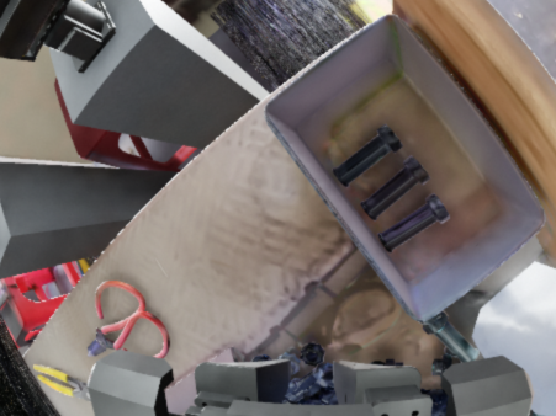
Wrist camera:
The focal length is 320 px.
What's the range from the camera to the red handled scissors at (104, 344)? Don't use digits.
Two hundred eighty-one millimetres
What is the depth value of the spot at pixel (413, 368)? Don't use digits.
One hundred fourteen millimetres
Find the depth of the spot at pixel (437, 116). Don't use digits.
One hundred eighty-five millimetres
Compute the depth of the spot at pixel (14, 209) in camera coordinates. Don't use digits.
Three hundred seventy-six millimetres
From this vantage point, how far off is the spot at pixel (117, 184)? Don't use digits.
Six hundred fifty-one millimetres
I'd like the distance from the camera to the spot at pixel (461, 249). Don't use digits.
One hundred eighty-four millimetres
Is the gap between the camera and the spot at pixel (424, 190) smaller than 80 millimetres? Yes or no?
No
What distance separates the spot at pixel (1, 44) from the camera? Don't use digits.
One hundred fifty-five millimetres
